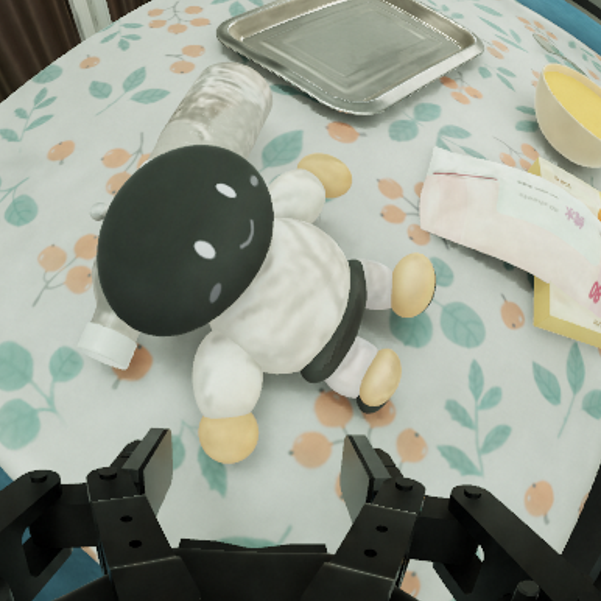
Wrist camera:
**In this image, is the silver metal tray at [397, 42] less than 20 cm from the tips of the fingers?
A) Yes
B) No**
B

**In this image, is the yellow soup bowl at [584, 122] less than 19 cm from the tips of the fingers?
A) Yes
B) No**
B

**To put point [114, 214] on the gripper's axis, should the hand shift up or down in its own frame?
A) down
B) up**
B

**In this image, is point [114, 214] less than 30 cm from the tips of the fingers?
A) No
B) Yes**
B

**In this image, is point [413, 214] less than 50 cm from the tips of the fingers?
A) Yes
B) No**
A

